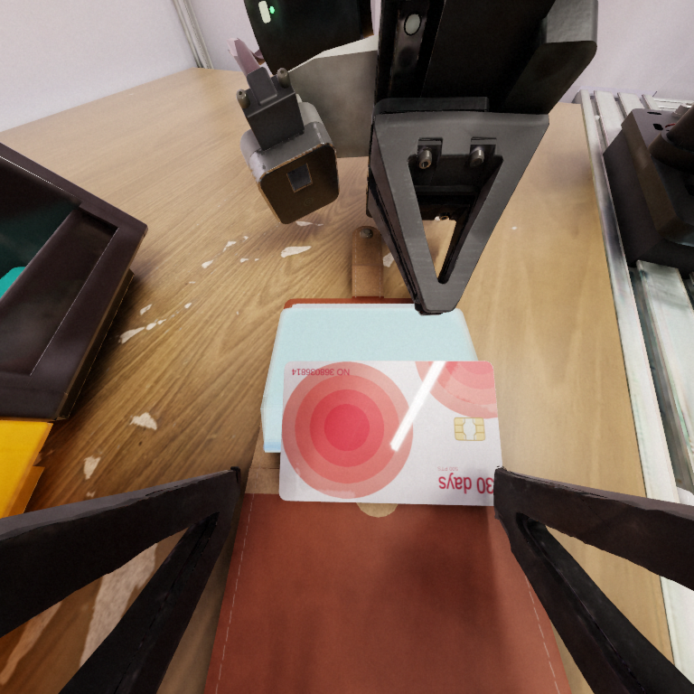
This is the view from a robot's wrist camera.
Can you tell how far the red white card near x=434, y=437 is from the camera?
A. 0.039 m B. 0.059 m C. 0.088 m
C.
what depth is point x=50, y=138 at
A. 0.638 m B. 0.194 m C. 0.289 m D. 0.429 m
C.
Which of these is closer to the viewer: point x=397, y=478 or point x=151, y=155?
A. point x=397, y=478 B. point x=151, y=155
A.
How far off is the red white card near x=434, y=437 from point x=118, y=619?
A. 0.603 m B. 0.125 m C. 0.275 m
B.
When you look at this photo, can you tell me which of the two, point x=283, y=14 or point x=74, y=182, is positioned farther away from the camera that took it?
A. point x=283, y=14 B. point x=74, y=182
B.
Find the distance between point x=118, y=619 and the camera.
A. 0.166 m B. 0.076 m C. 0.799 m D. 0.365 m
B.
